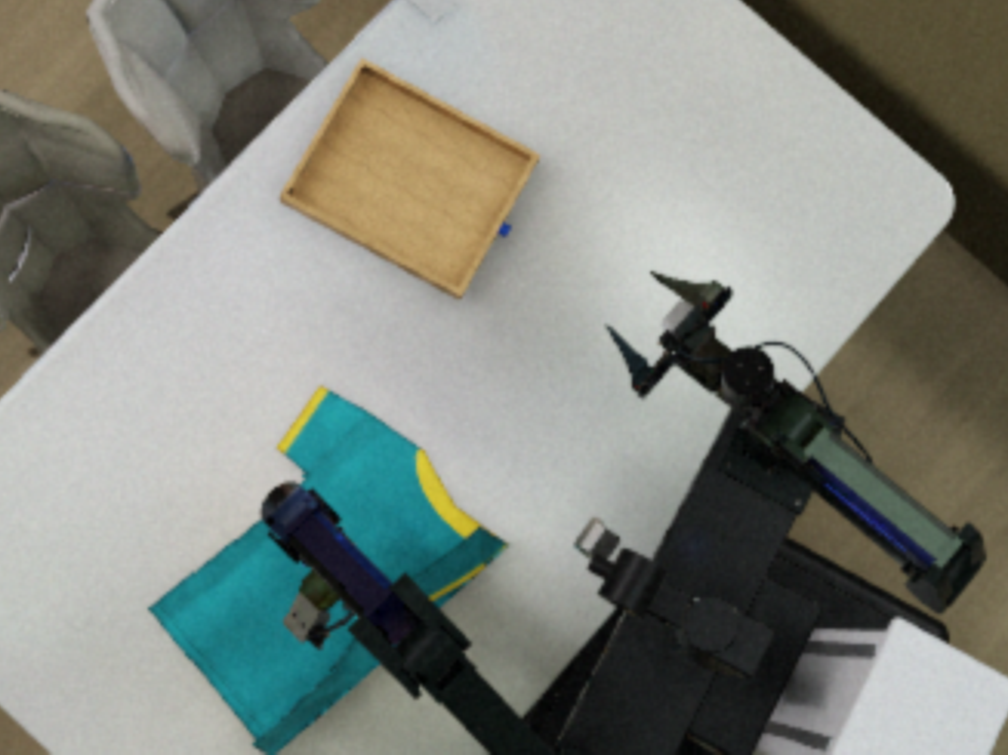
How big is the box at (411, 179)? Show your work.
Physical size ≈ 29.8 cm
Edges: (320, 129), (508, 232)
Size in pixels = √((508 − 320)² + (232 − 129)²) = 214 px
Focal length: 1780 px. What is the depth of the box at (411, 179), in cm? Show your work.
Depth = focal length × physical size ÷ size in pixels = 1780 × 29.8 ÷ 214 = 247.9 cm
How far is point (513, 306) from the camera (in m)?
2.465
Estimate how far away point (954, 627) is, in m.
3.184
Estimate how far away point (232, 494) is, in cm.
238.2
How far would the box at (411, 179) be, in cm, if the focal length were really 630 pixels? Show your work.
Depth = focal length × physical size ÷ size in pixels = 630 × 29.8 ÷ 214 = 87.7 cm
